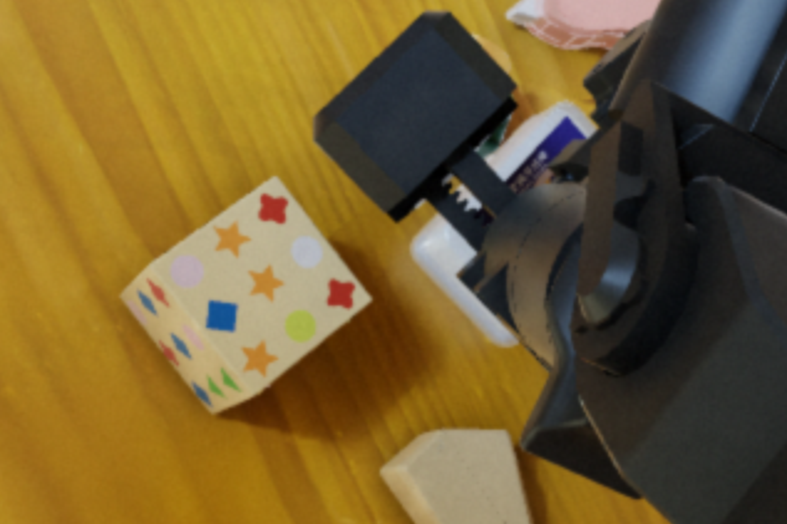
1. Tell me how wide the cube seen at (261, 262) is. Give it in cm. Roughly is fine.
Something like 7 cm.
